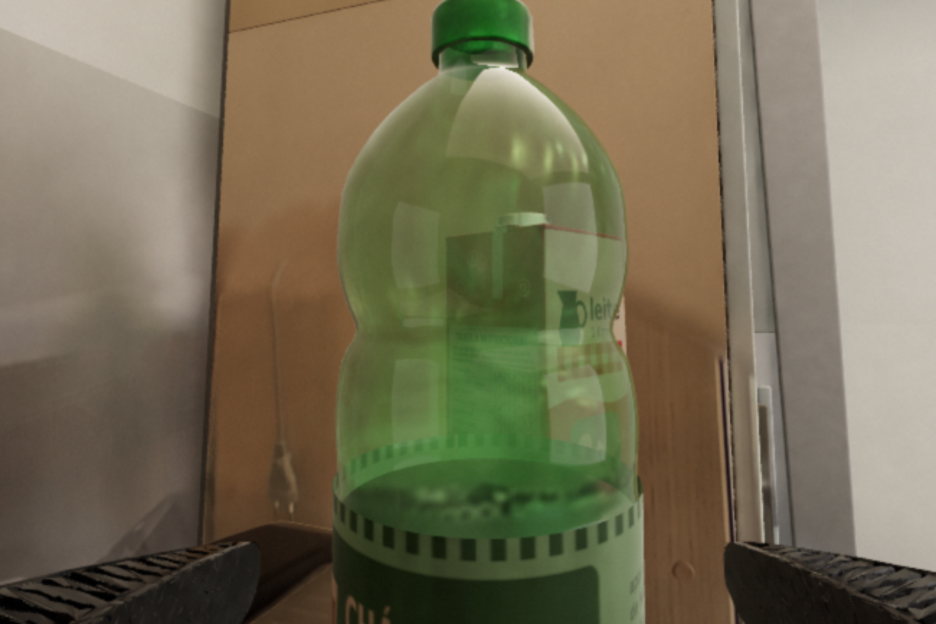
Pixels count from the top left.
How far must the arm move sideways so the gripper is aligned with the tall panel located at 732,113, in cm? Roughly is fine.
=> Right: 16cm.
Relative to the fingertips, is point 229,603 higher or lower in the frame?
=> Lower.
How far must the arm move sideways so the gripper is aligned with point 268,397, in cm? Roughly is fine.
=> Left: 19cm.
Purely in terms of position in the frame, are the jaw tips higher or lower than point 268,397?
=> Lower.
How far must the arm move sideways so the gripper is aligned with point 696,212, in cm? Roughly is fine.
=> Right: 14cm.
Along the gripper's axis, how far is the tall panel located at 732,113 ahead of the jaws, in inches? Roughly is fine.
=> About 8in.
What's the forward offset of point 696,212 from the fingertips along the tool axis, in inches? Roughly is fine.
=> About 9in.
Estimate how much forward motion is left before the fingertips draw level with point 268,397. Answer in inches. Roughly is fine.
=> About 13in.
